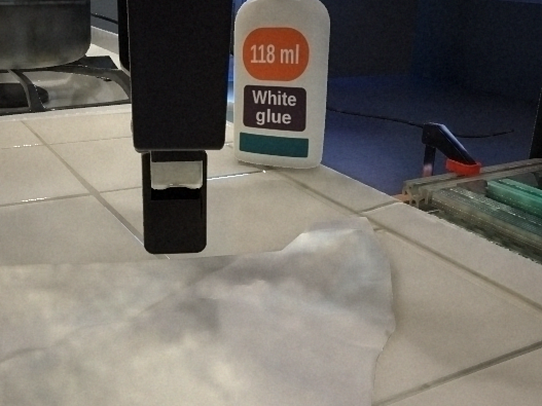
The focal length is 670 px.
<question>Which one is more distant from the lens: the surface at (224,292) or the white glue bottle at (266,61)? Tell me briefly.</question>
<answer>Probably the white glue bottle at (266,61).</answer>
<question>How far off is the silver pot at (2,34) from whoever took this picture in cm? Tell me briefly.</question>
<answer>59.9 cm.</answer>
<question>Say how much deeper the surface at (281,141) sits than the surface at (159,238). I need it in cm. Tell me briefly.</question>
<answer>18.2 cm.</answer>
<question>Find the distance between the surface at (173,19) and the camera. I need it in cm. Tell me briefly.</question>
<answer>That's 17.5 cm.</answer>
